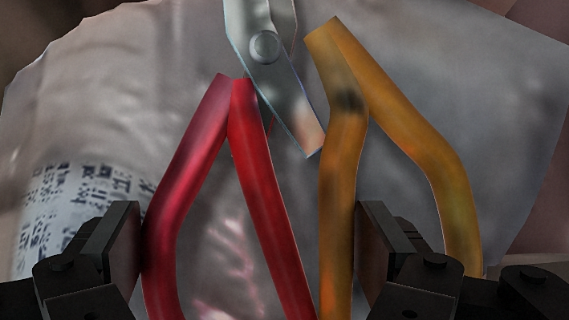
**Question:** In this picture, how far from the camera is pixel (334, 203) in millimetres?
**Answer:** 150 millimeters

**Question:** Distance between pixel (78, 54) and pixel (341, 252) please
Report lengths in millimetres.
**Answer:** 122 millimeters

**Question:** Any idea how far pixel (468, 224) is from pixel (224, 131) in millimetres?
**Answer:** 76 millimeters

